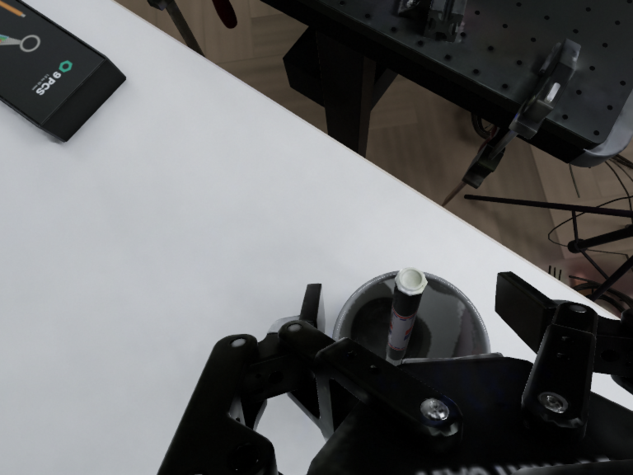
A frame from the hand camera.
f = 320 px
Prompt: Distance of the black hex key set box at 72,93 from the lens? Answer in a sentence.
Response: The depth at the black hex key set box at 72,93 is 342 millimeters.

Prompt: Not the pixel distance, the real one: how far is point 610,163 from the black hex key set box at 72,93? Answer in a sentence.
Response: The Euclidean distance from point 610,163 to the black hex key set box at 72,93 measures 1415 millimeters.

Prompt: At what distance from the camera does point 611,303 appear? Answer in a sentence.
Response: The z-distance from the camera to point 611,303 is 909 millimeters.

Prompt: What is the true 3D distance from point 233,80 to point 583,435? Answer in a sentence.
Response: Measured point to point, point 233,80 and point 583,435 are 399 millimeters apart.

Prompt: What is the range offset of point 233,80 behind point 583,435? Answer in a sentence.
Response: Seen from the camera, point 233,80 lies further off than point 583,435 by about 304 millimeters.

Prompt: Estimate the camera's range to point 91,116. Answer in a sentence.
Response: Point 91,116 appears at a camera distance of 371 millimeters.

Prompt: Distance of point 191,181 relative to point 611,303? Answer in a sentence.
Response: In the real scene, point 611,303 and point 191,181 are separated by 1214 millimeters, point to point.

Prompt: Compared with point 191,181, is point 610,163 farther from the camera?
Response: Yes

